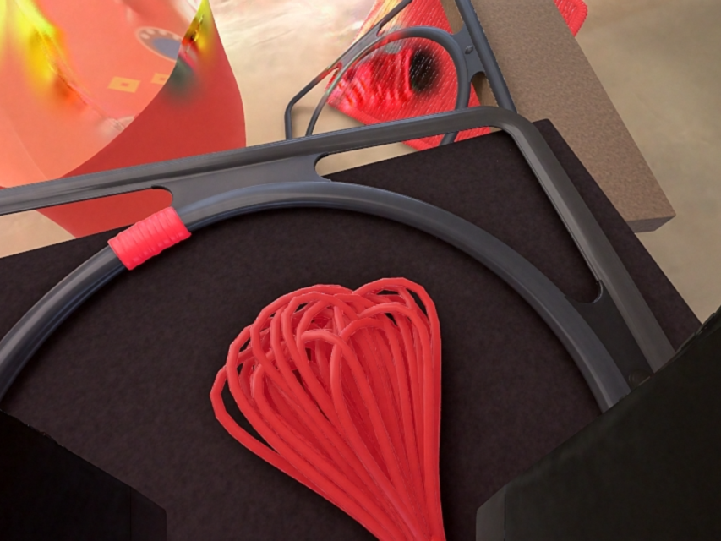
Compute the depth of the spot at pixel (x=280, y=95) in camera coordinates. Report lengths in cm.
71.0
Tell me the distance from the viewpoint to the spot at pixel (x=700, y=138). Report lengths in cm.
72.2
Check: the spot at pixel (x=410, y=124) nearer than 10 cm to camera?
no
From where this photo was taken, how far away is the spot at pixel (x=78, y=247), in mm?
183
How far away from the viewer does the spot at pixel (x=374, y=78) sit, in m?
0.691
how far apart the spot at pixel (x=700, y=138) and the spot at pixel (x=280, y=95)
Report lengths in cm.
72.4
